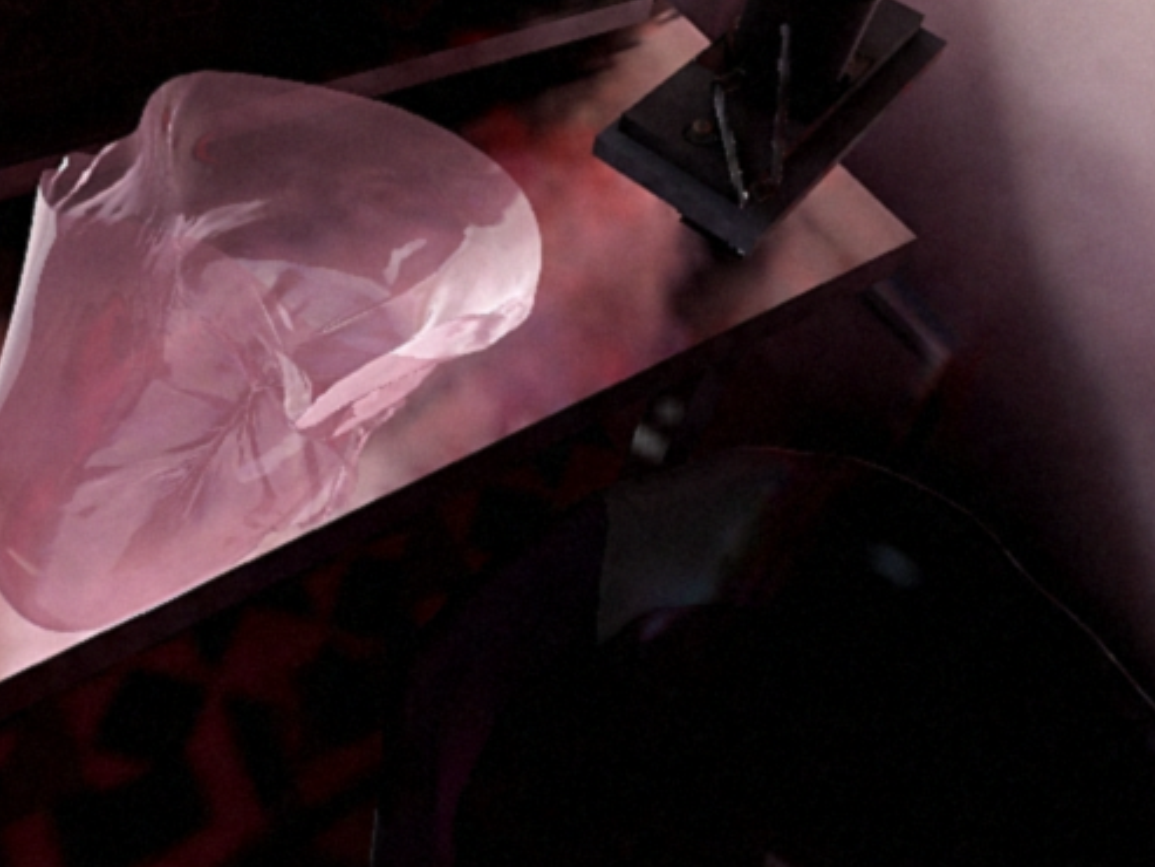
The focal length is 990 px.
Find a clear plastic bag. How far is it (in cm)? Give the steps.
Pixel: (158, 312)
Opposite edges: (40, 182), (356, 482)
Apparent size = sqrt((356 - 40)^2 + (482 - 182)^2) = 436 px
Real size ≈ 19.0 cm
Distance from the camera = focal length * real size / apparent size = 990 * 19.0 / 436 = 43.1 cm
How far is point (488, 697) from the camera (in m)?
0.819
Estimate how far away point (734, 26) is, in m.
0.536
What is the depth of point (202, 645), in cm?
120.4
